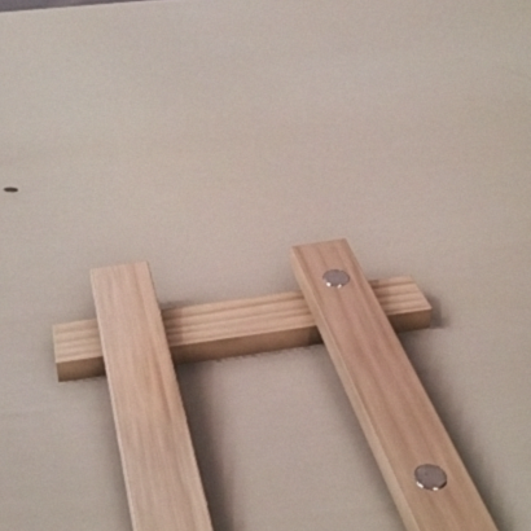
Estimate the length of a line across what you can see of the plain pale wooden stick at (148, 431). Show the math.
Actual size ≈ 1.7 cm
Edge pixels: (118, 437), (187, 425)
Size in pixels = √((187 − 118)² + (437 − 425)²) = 70 px
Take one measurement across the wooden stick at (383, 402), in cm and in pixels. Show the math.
Actual size ≈ 1.8 cm
Edge pixels: (356, 415), (422, 385)
Size in pixels = √((422 − 356)² + (415 − 385)²) = 72 px
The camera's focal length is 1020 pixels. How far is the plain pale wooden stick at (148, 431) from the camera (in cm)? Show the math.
Distance = focal length × actual size / size in pixels = 1020 × 1.7 / 70 = 24.8 cm
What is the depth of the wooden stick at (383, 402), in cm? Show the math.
Distance = focal length × actual size / size in pixels = 1020 × 1.8 / 72 = 25.5 cm
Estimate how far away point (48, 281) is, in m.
0.327
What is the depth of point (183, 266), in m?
0.332
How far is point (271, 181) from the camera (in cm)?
37.5
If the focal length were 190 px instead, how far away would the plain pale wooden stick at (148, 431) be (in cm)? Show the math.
Distance = focal length × actual size / size in pixels = 190 × 1.7 / 70 = 4.6 cm
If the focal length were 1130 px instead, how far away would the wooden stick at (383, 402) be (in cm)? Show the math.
Distance = focal length × actual size / size in pixels = 1130 × 1.8 / 72 = 28.2 cm
